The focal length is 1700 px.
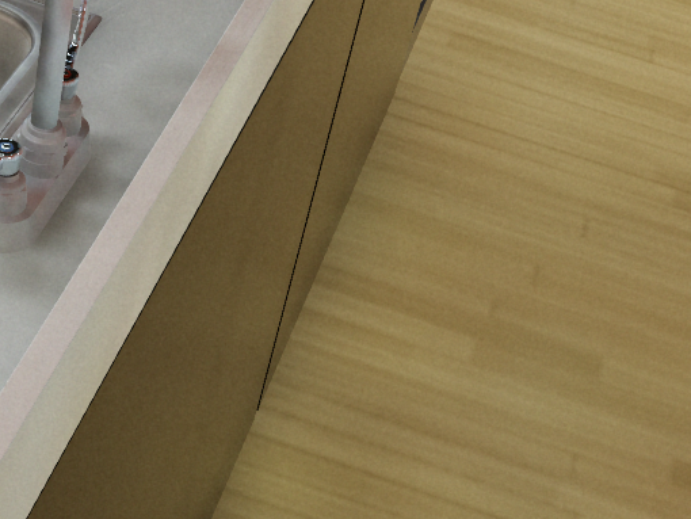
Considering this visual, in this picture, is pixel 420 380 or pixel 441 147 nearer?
pixel 420 380

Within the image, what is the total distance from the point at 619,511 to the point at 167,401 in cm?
109.5

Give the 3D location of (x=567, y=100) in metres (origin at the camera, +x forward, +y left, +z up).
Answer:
(3.112, -0.403, 0.288)

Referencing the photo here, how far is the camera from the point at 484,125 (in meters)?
2.987

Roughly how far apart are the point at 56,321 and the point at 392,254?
5.690ft

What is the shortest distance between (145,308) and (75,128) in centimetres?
15.7

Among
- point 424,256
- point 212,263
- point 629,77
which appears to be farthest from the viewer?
point 629,77

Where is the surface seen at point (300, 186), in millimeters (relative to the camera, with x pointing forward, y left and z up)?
(1871, 50, 81)

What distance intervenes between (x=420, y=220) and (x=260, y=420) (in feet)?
1.870

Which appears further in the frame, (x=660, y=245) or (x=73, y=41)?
(x=660, y=245)

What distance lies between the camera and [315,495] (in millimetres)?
2206

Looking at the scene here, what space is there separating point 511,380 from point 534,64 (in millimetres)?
904

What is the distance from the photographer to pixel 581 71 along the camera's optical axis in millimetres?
3207

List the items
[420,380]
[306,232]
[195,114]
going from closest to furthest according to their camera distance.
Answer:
[195,114], [306,232], [420,380]

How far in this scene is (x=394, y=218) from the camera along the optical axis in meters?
2.715

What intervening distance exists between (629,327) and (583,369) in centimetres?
14.6

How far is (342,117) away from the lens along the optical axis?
6.922 ft

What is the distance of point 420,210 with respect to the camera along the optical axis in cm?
274.8

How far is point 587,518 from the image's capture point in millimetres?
2285

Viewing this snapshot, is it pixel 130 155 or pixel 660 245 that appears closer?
pixel 130 155

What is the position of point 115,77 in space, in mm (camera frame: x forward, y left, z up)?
(1303, 176, 140)

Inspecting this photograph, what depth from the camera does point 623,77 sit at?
126.84 inches

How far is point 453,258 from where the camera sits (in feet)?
8.754
